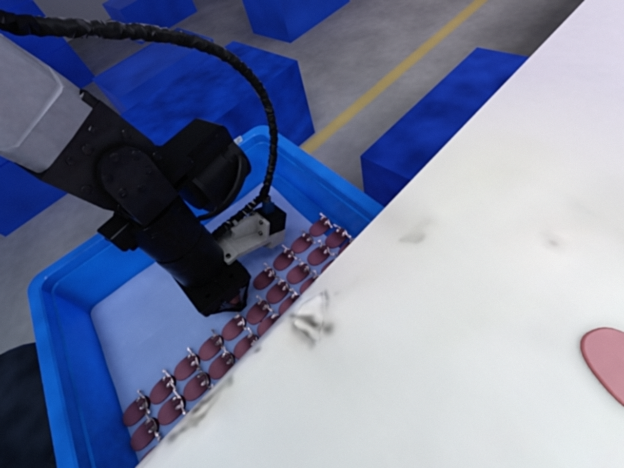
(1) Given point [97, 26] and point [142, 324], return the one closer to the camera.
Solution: point [97, 26]
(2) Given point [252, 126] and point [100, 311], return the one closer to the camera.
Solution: point [100, 311]
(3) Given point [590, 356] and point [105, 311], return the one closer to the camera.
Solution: point [590, 356]
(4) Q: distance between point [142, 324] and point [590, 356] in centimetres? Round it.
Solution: 48 cm
